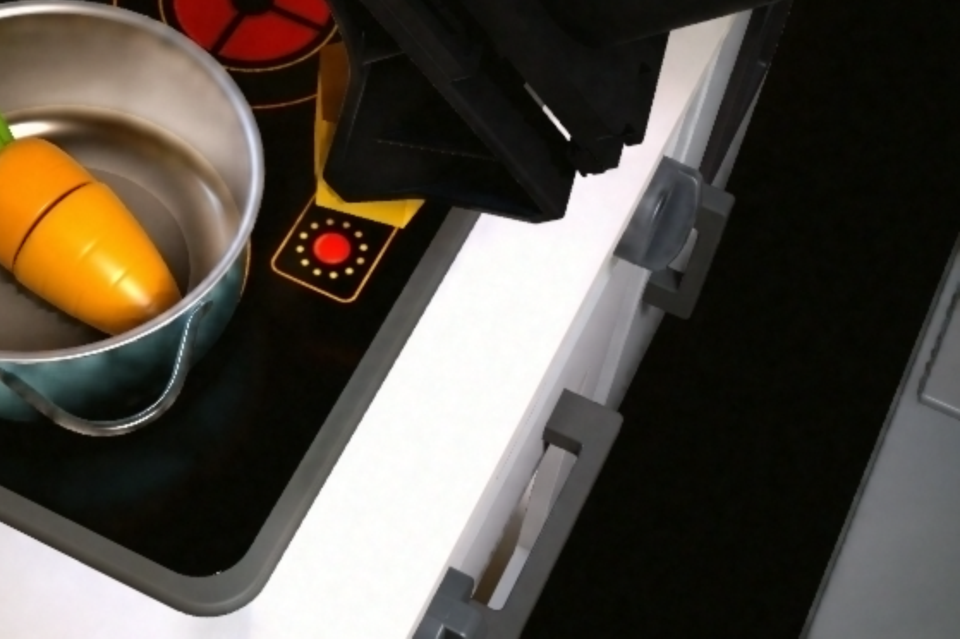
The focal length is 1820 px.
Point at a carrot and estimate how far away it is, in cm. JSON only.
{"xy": [79, 253], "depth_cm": 50.6}
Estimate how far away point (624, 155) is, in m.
0.584
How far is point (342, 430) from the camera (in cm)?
52.1
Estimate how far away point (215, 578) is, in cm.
49.5
